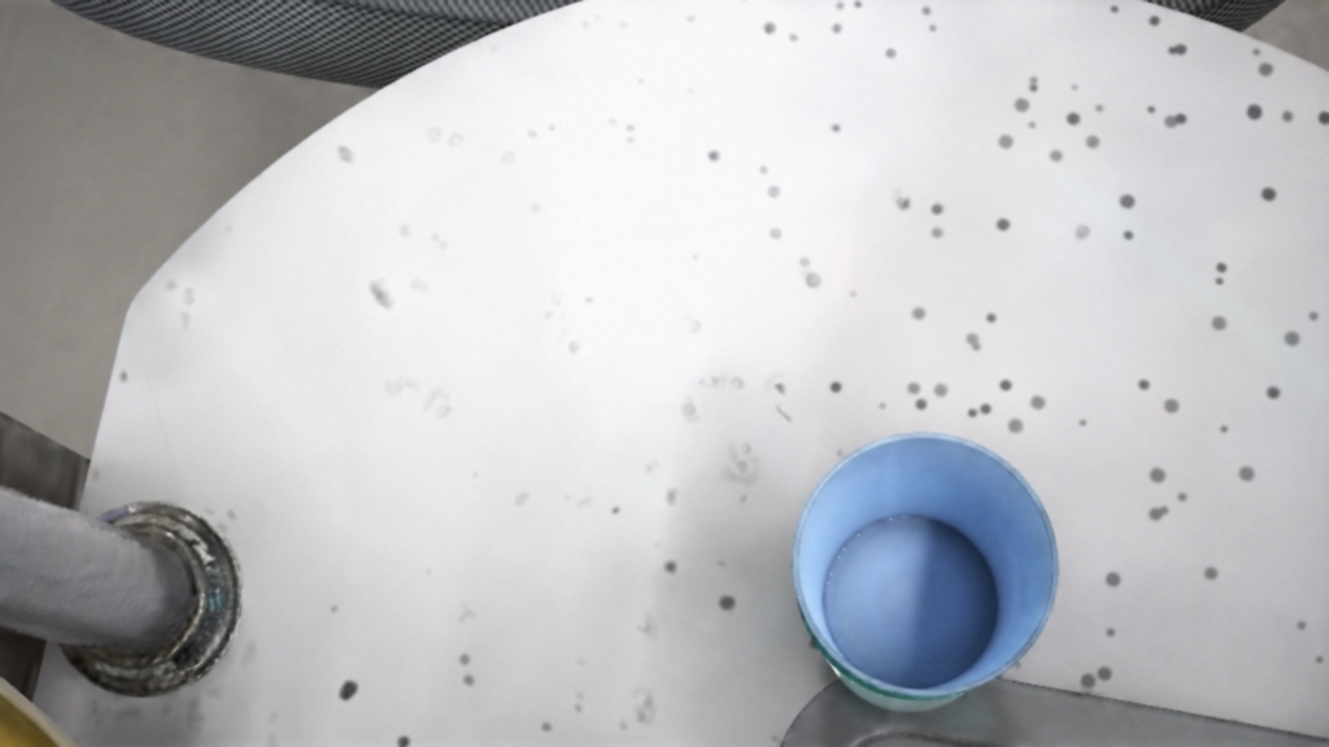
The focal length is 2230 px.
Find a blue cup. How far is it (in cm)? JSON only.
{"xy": [944, 584], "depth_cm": 46.6}
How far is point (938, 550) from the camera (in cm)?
46.8
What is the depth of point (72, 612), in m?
0.43
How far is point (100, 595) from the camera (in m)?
0.44
